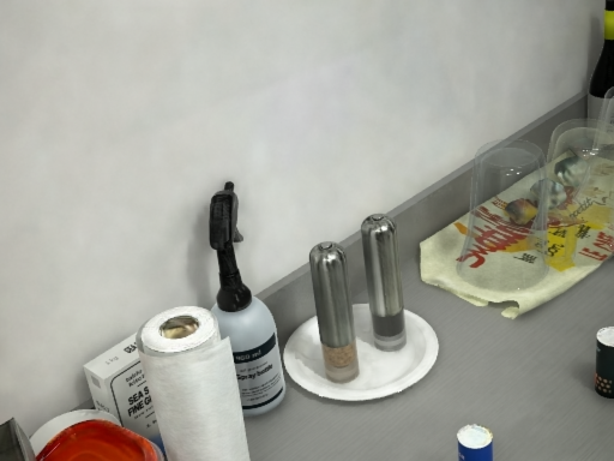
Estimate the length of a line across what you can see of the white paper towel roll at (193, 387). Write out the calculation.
Real size ~ 9.5 cm
Endpoints: (151, 396), (237, 379)
Apparent size = sqrt((237 - 151)**2 + (396 - 379)**2) = 88 px
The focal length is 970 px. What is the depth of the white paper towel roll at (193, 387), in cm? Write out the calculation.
Depth = focal length * real size / apparent size = 970 * 9.5 / 88 = 104.7 cm
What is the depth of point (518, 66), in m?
1.71
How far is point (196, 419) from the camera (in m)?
1.05
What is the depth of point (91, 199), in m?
1.16
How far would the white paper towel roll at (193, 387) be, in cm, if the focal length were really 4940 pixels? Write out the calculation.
Depth = focal length * real size / apparent size = 4940 * 9.5 / 88 = 533.3 cm
